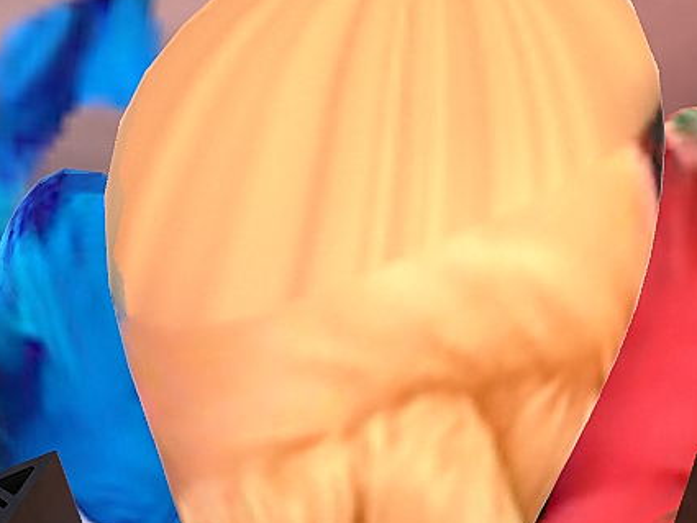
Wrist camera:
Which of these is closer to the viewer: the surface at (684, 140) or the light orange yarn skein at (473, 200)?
The light orange yarn skein at (473, 200)

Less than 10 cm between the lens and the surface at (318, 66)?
Yes

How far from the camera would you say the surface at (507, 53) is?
About 8.2 cm

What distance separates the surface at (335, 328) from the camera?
About 8.6 cm

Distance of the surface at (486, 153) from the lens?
About 8.3 cm

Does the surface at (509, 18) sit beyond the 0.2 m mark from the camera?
No

